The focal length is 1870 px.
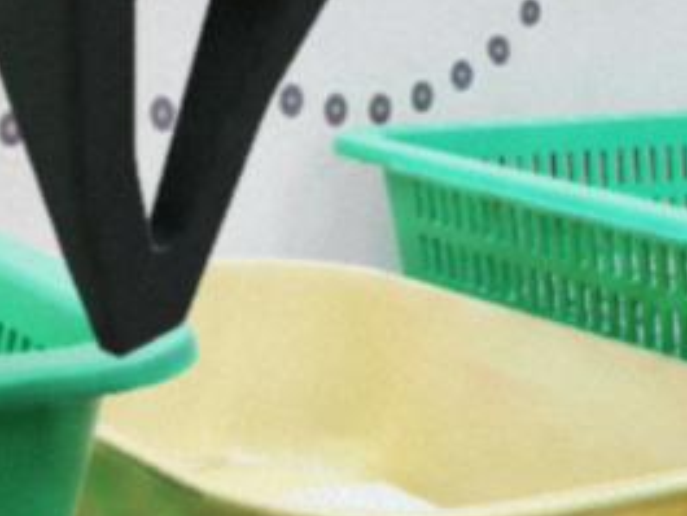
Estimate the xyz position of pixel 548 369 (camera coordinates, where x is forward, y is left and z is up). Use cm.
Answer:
(52.3, -5.6, -3.1)

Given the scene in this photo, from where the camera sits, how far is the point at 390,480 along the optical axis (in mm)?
574

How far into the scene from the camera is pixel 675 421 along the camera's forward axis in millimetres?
484

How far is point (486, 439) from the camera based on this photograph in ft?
1.779

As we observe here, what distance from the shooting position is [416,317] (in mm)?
572

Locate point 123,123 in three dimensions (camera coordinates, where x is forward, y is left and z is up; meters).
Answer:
(0.221, 0.026, 0.016)

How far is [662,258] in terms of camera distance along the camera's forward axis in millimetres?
508

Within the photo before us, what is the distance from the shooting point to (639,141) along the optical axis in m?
0.695

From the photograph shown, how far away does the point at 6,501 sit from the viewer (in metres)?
0.329

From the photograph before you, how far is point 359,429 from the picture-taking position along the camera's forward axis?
23.25 inches

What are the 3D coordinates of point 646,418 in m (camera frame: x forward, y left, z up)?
(0.493, -0.077, -0.042)

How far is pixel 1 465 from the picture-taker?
0.326 m
